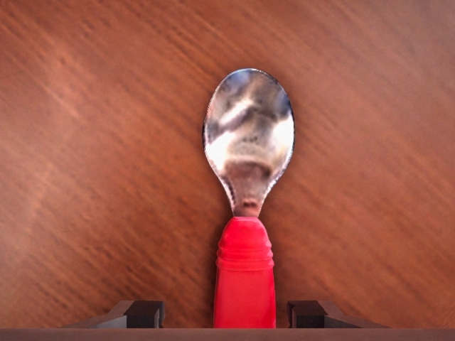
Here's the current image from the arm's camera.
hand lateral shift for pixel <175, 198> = 1.9 cm to the left.
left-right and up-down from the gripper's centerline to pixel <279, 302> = 2.0 cm to the right; 0.2 cm up.
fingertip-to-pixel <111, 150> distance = 7.4 cm.
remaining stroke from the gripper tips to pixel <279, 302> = 1.3 cm.
